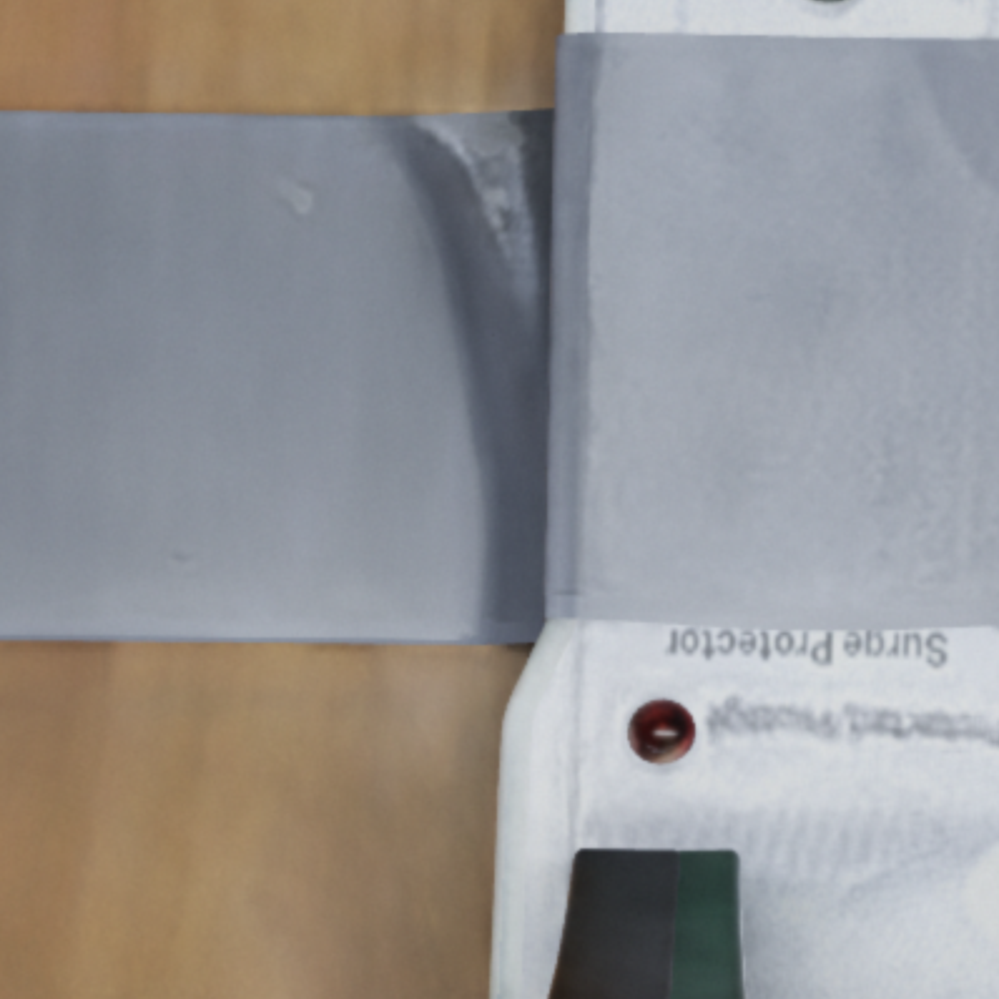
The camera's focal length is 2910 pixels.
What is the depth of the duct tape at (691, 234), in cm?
23.3
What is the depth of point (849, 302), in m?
0.231
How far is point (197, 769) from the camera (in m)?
0.255
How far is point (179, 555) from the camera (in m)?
0.256
